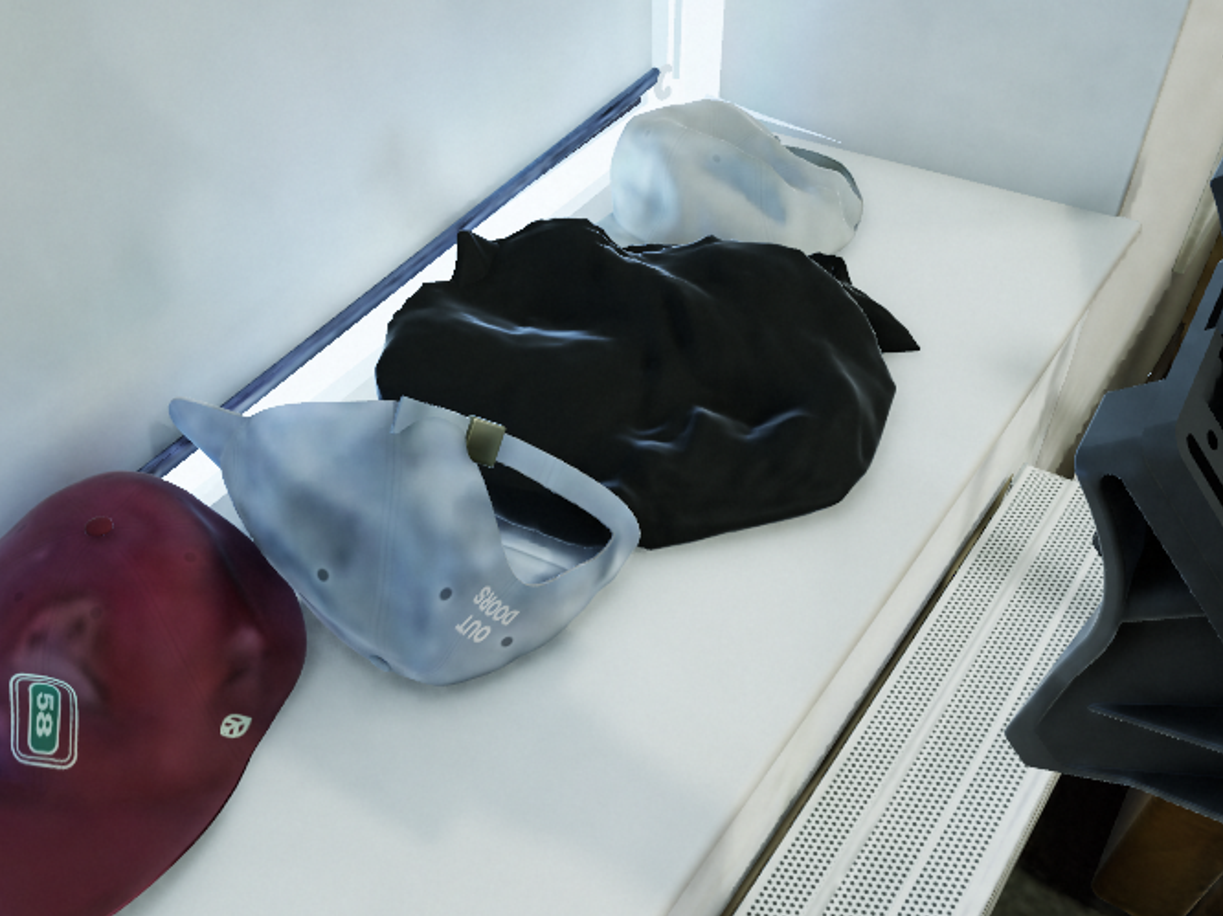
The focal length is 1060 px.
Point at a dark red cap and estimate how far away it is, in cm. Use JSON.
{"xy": [111, 643], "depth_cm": 51.0}
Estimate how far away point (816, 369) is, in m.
0.67
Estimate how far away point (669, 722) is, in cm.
54.8
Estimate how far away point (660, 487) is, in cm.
62.6
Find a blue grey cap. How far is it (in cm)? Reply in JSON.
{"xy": [370, 485], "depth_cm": 52.3}
